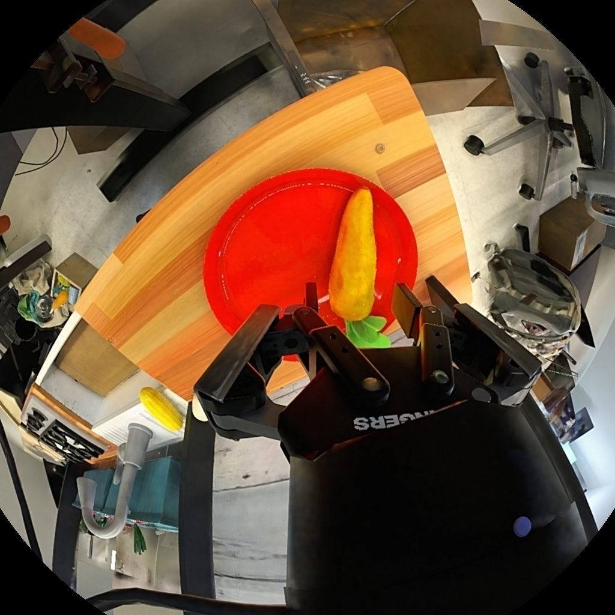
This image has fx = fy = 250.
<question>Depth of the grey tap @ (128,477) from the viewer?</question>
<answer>approximately 26.3 cm</answer>
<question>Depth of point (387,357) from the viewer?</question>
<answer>approximately 9.4 cm</answer>
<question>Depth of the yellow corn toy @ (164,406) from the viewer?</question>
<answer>approximately 28.0 cm</answer>
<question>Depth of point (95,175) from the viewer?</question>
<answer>approximately 52.6 cm</answer>
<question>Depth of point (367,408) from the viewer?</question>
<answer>approximately 7.4 cm</answer>
